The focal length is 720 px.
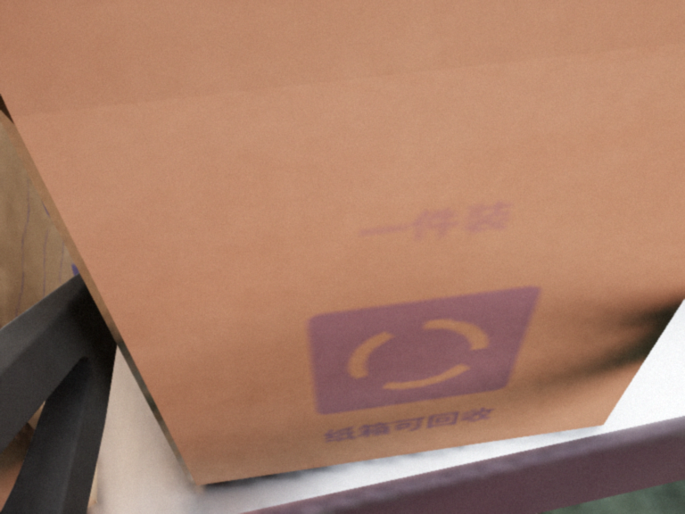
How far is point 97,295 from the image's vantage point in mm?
92

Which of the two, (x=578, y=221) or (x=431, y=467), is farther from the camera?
(x=431, y=467)

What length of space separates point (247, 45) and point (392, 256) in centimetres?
3.7

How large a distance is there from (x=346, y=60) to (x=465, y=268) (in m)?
0.04

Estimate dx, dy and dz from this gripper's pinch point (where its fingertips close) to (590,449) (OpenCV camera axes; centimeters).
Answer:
(4.2, 3.4, 3.0)

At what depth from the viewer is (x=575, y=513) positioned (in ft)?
2.78

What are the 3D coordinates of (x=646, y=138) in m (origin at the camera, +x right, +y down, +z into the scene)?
(0.035, -0.013, 0.082)

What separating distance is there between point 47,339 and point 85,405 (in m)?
0.02

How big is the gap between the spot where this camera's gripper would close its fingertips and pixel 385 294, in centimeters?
2.3

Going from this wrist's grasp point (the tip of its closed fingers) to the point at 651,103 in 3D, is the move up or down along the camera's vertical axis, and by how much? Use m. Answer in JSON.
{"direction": "up", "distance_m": 0.023}

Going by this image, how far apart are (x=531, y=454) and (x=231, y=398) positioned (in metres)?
0.07

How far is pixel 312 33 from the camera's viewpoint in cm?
6.5

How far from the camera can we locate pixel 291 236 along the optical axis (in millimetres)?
87

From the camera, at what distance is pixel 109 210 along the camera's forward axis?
79 millimetres

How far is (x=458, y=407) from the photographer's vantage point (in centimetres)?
13.3

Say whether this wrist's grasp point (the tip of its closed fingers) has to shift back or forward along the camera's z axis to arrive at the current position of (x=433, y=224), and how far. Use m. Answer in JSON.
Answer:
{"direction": "back", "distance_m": 0.034}

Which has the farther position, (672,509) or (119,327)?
(672,509)

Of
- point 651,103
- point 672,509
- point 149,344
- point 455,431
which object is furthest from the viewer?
point 672,509

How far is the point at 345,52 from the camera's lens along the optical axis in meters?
0.07

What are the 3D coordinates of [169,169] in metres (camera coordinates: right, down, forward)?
(-0.018, -0.009, 0.075)

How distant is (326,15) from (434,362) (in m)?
0.07

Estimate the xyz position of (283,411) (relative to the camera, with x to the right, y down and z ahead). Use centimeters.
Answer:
(-1.0, 2.7, 12.4)

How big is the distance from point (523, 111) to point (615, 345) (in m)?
0.06

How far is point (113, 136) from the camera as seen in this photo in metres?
0.07

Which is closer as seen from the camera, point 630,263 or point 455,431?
point 630,263

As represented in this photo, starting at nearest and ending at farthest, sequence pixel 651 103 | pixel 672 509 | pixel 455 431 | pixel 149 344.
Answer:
1. pixel 651 103
2. pixel 149 344
3. pixel 455 431
4. pixel 672 509

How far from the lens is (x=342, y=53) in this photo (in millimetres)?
67
